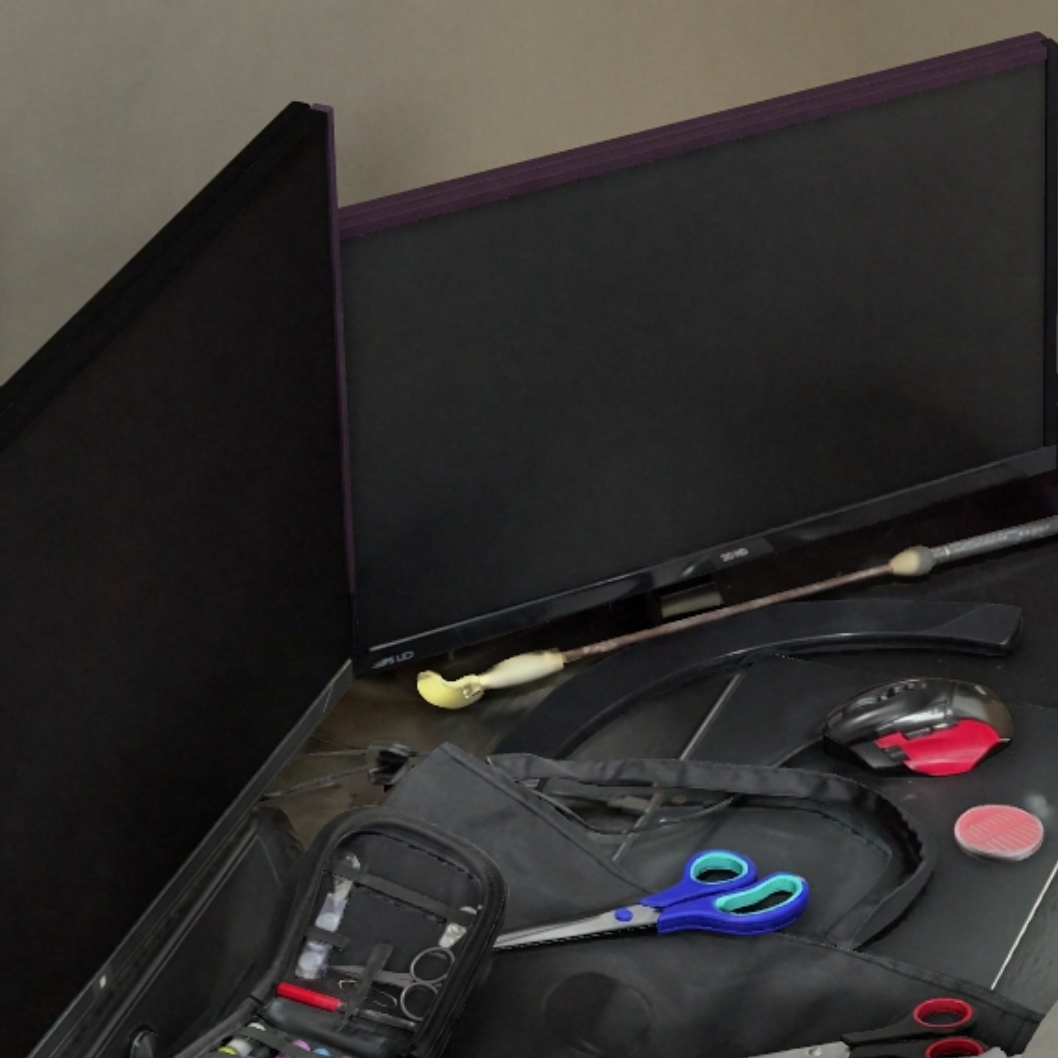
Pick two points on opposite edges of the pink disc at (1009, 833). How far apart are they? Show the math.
Real size ≈ 5.4 cm
Endpoints: (955, 833), (1043, 833)
Size in pixels = 1043 - 955 = 88 px
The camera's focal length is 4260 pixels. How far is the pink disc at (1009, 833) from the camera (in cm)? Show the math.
Depth = focal length · real size / size in pixels = 4260 · 5.4 / 88 = 261.4 cm
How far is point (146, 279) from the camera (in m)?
2.223
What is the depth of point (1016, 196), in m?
2.675
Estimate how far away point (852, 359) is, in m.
2.674
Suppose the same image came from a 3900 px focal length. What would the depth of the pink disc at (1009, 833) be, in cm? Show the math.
Depth = focal length · real size / size in pixels = 3900 · 5.4 / 88 = 239.3 cm
